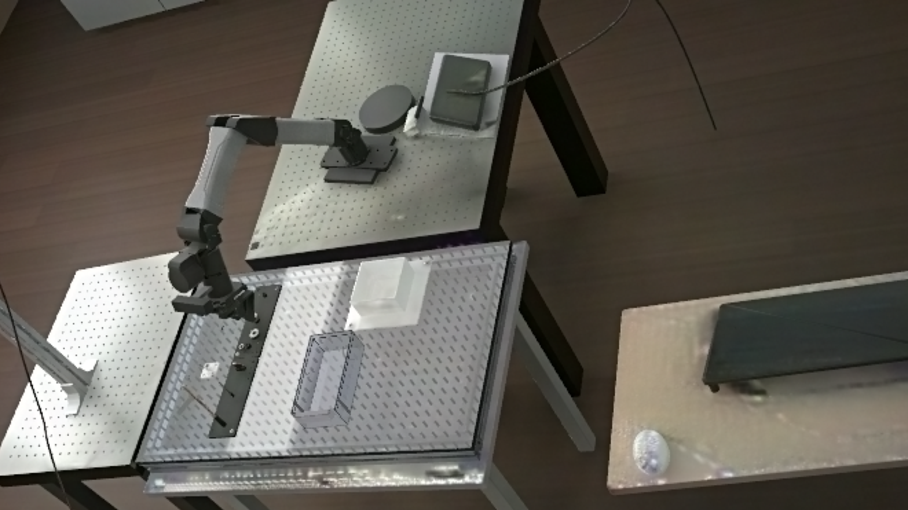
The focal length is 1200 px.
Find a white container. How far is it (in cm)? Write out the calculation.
Location: (403, 282)
Edges: (381, 328), (395, 258)
Apparent size = sqrt((395 - 381)^2 + (328 - 258)^2) = 71 px
Real size ≈ 15.4 cm
Depth = focal length * real size / apparent size = 1200 * 15.4 / 71 = 260.3 cm
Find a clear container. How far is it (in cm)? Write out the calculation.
Location: (332, 371)
Edges: (317, 427), (338, 331)
Apparent size = sqrt((338 - 317)^2 + (427 - 331)^2) = 98 px
Real size ≈ 20.9 cm
Depth = focal length * real size / apparent size = 1200 * 20.9 / 98 = 255.9 cm
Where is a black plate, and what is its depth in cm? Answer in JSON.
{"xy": [264, 297], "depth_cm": 274.1}
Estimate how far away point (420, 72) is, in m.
2.977
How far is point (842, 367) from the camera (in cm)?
203.7
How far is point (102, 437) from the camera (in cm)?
270.8
